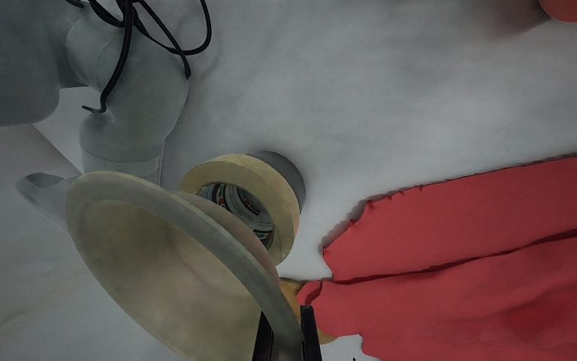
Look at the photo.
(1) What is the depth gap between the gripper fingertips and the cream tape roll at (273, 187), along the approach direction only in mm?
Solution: 44 mm
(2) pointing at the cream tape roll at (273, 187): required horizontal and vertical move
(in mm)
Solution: Left: 10 mm, up: 65 mm
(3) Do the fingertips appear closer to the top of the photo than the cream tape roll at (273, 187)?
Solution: No
